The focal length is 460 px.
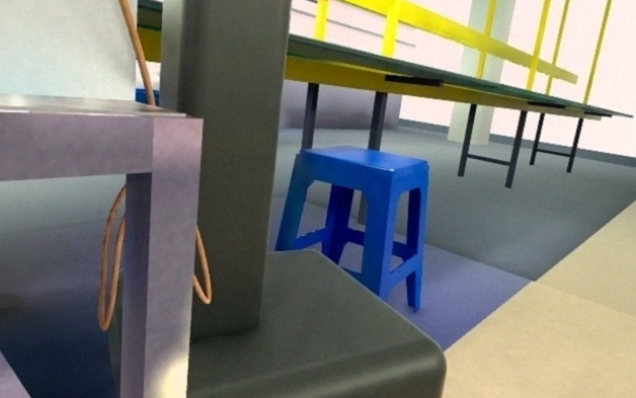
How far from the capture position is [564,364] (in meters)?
1.166

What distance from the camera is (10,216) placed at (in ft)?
5.812

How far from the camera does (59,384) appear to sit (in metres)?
0.913

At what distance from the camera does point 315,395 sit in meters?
0.593

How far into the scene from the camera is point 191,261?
0.326 meters

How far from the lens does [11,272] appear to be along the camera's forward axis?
1.332m

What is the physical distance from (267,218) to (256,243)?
3.9 centimetres

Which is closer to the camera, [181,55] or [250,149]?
[181,55]

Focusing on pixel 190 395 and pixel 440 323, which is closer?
pixel 190 395

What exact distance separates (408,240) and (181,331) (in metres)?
1.077

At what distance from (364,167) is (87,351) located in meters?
0.730

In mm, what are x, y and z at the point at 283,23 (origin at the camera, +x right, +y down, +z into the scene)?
(-45, -226, 587)

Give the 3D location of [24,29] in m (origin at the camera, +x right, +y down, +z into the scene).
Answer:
(-0.176, -0.102, 0.282)

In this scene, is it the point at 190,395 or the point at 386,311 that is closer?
the point at 190,395

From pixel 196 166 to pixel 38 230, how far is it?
1.635m

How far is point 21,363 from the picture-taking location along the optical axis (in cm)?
96.3

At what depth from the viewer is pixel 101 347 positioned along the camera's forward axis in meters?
1.038
